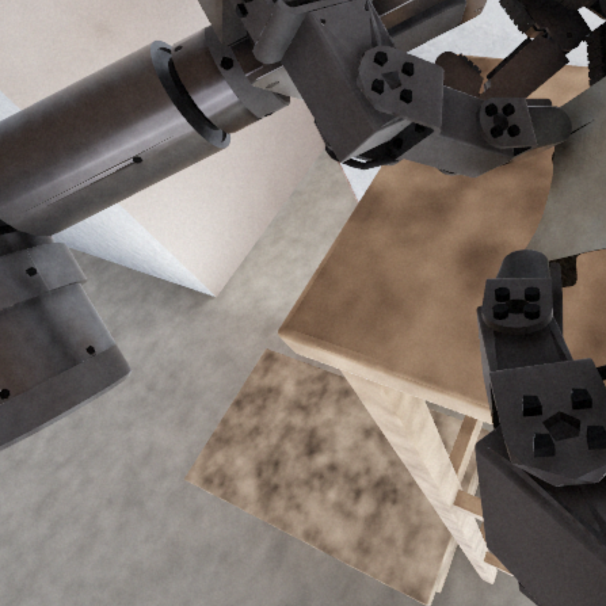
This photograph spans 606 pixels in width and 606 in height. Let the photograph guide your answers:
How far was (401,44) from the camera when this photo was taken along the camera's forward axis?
0.686ft

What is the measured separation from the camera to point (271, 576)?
5.715 ft

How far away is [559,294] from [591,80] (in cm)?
13.5

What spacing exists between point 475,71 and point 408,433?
317mm

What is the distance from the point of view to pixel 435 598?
1.506 meters

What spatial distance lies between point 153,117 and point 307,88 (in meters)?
0.085

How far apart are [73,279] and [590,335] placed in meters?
0.252

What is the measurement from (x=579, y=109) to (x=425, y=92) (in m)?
0.070

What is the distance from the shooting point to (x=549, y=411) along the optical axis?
8.5cm

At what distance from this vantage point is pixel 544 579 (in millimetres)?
86

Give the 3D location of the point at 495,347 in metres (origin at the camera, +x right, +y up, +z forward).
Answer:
(0.044, -0.010, 0.111)

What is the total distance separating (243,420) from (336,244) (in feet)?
4.178

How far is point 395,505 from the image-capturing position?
128.1 centimetres

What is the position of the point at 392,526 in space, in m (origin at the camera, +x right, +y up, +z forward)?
(0.229, -0.498, 1.261)

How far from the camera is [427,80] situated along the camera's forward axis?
0.467ft

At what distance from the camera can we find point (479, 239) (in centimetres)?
30.6

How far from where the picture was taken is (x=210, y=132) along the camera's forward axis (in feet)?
0.804

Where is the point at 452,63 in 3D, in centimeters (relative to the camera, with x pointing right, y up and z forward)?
(7.0, 11.2, 22.2)
